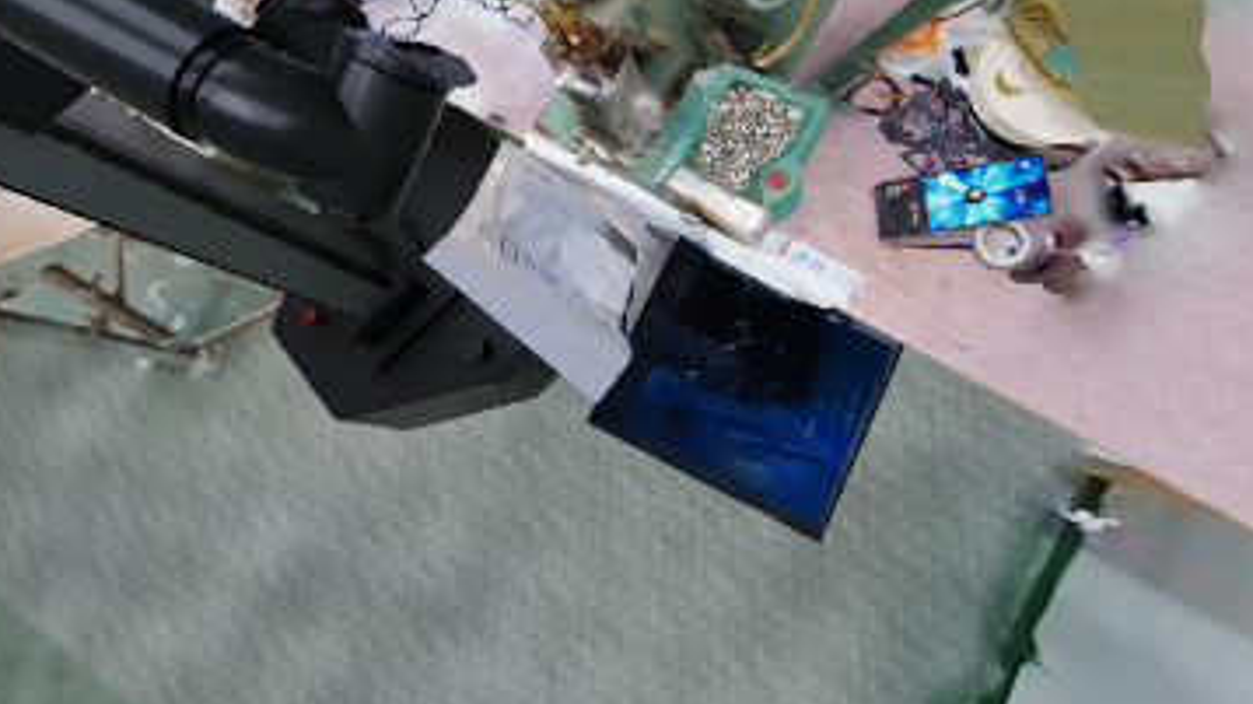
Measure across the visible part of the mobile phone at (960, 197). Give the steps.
Actual size ≈ 19.7 cm
Opposite edges: (875, 211), (1049, 184)
Size in the image = √((1049 - 875)² + (211 - 184)²) = 176 px
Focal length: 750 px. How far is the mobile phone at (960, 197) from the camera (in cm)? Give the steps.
Distance from the camera = focal length × actual size / size in the image = 750 × 19.7 / 176 = 83.9 cm
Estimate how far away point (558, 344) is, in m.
1.245
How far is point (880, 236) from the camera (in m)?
0.926
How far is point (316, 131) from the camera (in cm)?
48.5
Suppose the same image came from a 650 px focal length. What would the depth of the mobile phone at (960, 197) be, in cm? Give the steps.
Distance from the camera = focal length × actual size / size in the image = 650 × 19.7 / 176 = 72.8 cm
